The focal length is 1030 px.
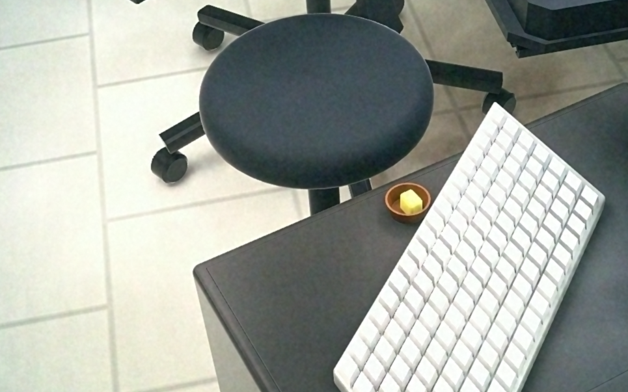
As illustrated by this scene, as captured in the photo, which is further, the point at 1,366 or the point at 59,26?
the point at 59,26

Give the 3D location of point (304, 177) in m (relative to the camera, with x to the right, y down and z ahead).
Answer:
(-0.010, -0.020, 1.094)

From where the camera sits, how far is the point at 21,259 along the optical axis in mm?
1634

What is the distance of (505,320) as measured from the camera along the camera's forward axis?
84.2 cm

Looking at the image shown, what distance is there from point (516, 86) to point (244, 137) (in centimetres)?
86.5

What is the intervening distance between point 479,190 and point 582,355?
0.595ft

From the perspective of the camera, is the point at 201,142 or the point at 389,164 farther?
the point at 201,142

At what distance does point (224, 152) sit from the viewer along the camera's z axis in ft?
3.707

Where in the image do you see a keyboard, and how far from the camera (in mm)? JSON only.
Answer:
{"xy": [498, 285], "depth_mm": 867}

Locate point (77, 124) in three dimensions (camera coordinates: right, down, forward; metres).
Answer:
(-0.423, -0.128, 1.848)

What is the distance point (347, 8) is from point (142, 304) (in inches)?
31.07

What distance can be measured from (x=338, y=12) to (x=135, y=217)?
628 millimetres

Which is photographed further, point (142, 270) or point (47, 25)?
point (47, 25)

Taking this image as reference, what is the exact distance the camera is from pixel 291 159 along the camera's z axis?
1.088m

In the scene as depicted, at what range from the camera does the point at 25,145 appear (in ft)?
5.962

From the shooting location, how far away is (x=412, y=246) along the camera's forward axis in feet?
2.963

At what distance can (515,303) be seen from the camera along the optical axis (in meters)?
0.853

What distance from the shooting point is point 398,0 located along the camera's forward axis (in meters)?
1.977
